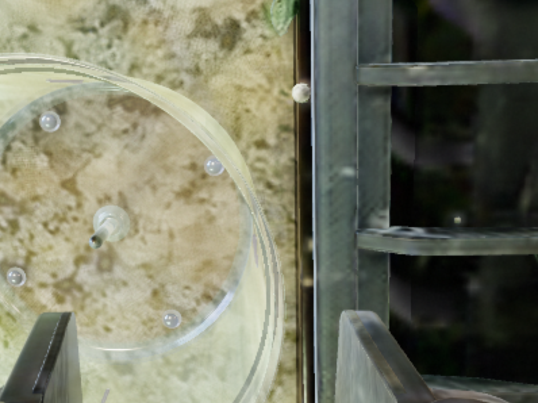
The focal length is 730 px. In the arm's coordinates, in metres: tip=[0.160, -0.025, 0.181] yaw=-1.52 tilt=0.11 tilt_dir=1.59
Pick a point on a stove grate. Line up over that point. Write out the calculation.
Stove grate: pixel (348, 183)
Spot straight below the gripper: (239, 195)
Gap right in the picture ≈ 0.040 m
Gap up in the picture ≈ 0.009 m
Picture right, in the arm's axes = (cos(yaw), sin(yaw)) = (cos(-1.52), sin(-1.52)) = (0.051, -0.999)
Picture up, in the arm's axes = (-sin(yaw), cos(yaw)) = (0.999, 0.051)
Move = gap right * picture right + gap up * picture up = 0.040 * (0.051, -0.999) + 0.009 * (0.999, 0.051) = (0.011, -0.040) m
Target = tip + move = (0.160, -0.025) + (0.011, -0.040) = (0.171, -0.065) m
Length of the move = sqrt(0.011^2 + (-0.040)^2) = 0.041 m
Lined up before the move (within 0.02 m)? 0.041 >= 0.02, so no
